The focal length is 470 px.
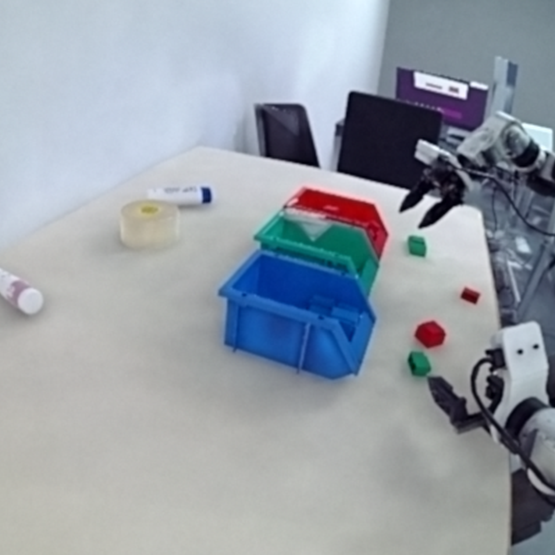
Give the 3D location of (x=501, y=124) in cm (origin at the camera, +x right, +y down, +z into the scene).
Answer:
(36.6, -25.0, 68.4)

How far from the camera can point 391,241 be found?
900mm

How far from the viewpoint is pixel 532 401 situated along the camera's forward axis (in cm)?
38.3

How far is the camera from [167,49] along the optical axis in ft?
3.42

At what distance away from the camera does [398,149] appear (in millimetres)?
2005

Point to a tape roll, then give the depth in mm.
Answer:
[137,227], 735 mm

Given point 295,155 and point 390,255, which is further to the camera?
point 295,155

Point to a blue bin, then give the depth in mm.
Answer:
[256, 313], 529 mm

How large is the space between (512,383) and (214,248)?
0.53m

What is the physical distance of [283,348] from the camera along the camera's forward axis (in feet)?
1.77

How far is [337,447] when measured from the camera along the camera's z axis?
1.474ft

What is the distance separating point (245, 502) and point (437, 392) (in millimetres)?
220

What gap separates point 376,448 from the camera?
45.2 cm

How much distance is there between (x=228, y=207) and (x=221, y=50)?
2.182ft

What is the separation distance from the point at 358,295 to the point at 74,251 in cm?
46.3

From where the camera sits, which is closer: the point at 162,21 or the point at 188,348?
the point at 188,348

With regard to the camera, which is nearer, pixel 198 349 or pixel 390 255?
pixel 198 349

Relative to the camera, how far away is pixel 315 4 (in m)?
2.09

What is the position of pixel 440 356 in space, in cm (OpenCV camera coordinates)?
(21.9, 10.3, 59.9)
